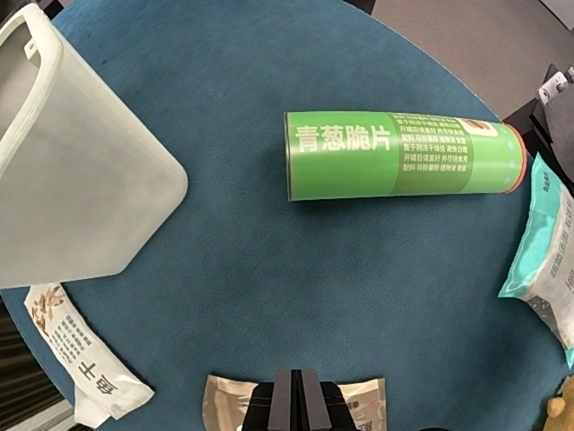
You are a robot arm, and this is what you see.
| measured depth of the white snack bag at <95, 385> | 178 millimeters |
| farther item, the green snack can at <327, 149> vs point <178, 264> | point <178, 264> |
| foreground pick, point <154, 171> vs the white bin at <28, 116> | the white bin at <28, 116> |
